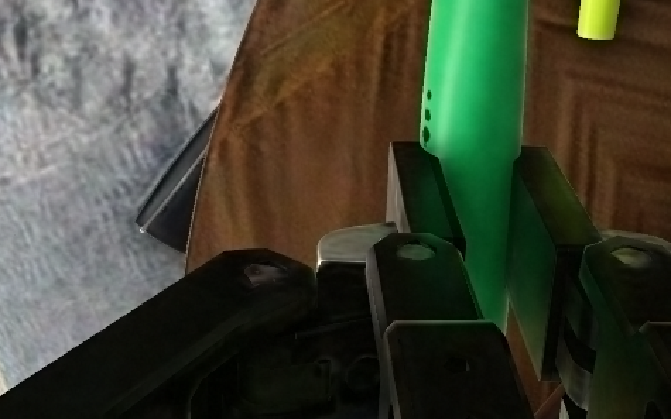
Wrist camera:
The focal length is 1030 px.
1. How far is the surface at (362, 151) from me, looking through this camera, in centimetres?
around 25 cm
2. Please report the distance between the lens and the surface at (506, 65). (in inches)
around 6 in
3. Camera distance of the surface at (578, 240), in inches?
around 5 in
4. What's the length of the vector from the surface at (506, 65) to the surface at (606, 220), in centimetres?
around 12 cm
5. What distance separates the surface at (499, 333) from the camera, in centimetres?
around 10 cm
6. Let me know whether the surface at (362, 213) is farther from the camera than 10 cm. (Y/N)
Y
